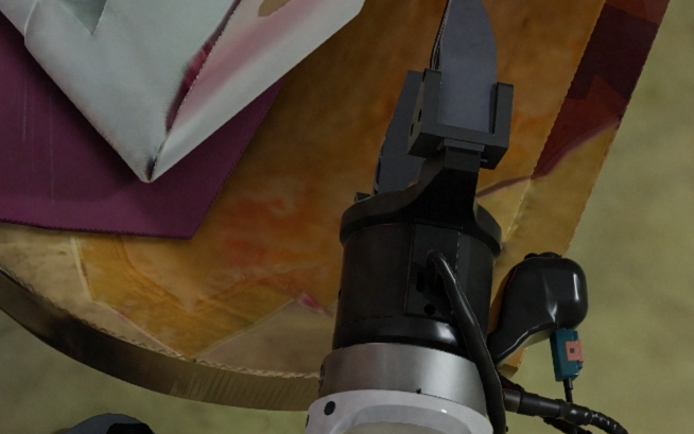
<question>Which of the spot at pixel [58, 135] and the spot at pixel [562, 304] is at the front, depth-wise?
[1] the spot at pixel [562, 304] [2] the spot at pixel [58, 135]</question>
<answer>1</answer>
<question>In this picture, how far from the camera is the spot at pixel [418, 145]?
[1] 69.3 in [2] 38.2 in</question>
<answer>2</answer>
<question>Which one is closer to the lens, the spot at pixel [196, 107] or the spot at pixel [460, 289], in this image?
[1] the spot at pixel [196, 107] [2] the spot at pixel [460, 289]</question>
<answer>2</answer>
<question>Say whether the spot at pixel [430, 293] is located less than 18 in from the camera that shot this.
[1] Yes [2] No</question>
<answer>2</answer>
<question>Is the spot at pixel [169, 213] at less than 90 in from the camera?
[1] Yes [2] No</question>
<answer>1</answer>
